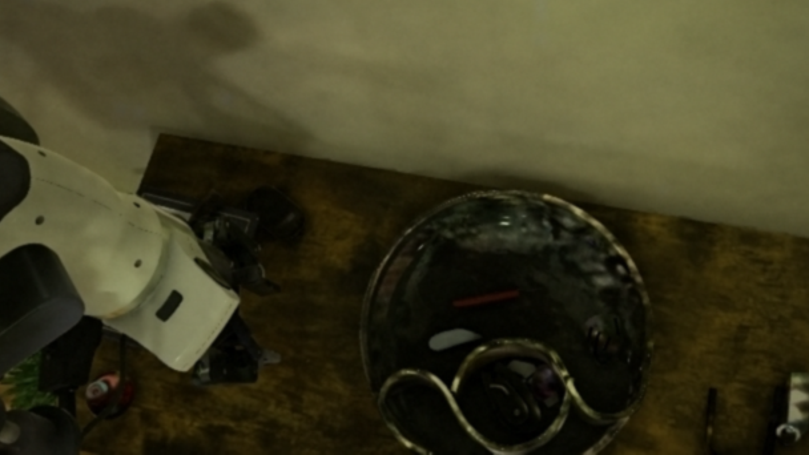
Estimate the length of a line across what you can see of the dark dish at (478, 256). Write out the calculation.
True span: about 27.8 cm
Edge pixels: (360, 321), (653, 321)
Apparent span = 653 - 360 = 293 px
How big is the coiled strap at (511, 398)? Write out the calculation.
True span: about 7.0 cm
Edge pixels: (495, 365), (528, 432)
Apparent span = sqrt((528 - 495)^2 + (432 - 365)^2) = 75 px
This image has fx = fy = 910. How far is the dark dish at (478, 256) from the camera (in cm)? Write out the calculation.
Distance from the camera = focal length * true span / apparent span = 910 * 27.8 / 293 = 86.3 cm
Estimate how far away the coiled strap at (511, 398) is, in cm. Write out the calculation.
Distance from the camera = focal length * true span / apparent span = 910 * 7.0 / 75 = 84.9 cm
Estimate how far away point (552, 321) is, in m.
0.892
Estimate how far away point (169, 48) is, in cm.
85.2
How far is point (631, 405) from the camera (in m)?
0.819
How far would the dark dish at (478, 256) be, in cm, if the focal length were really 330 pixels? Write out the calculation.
Distance from the camera = focal length * true span / apparent span = 330 * 27.8 / 293 = 31.3 cm
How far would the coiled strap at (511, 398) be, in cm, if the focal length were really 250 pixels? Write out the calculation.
Distance from the camera = focal length * true span / apparent span = 250 * 7.0 / 75 = 23.3 cm
